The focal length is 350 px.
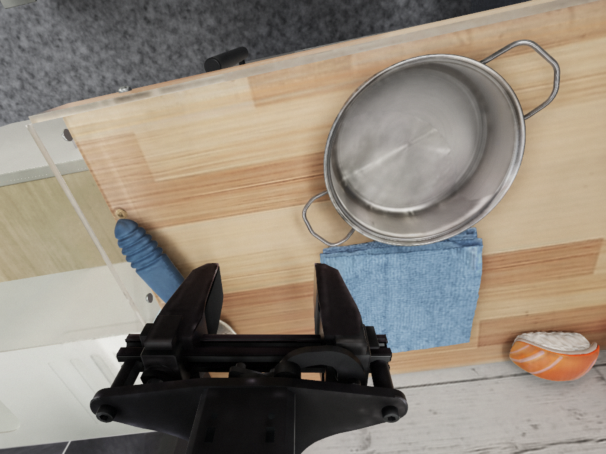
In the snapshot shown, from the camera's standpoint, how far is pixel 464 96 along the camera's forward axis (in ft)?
0.613

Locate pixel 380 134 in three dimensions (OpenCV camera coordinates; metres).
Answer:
(0.043, -0.052, 0.197)

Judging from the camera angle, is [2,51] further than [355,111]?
Yes

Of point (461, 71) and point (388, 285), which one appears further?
point (388, 285)

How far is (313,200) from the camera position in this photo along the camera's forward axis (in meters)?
0.196

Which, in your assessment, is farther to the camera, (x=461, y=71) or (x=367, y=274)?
(x=367, y=274)

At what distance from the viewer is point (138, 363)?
12.7 cm

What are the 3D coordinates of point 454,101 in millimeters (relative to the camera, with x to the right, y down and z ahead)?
(81, -67, 188)

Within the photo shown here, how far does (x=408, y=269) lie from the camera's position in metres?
0.238

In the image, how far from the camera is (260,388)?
0.107m

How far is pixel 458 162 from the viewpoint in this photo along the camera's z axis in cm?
20.5

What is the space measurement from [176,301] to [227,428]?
59mm

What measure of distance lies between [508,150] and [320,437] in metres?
0.159

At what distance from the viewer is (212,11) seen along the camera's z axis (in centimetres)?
62.2

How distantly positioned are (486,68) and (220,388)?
164 mm

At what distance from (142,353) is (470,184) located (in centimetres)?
18.7

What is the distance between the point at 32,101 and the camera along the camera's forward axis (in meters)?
0.698
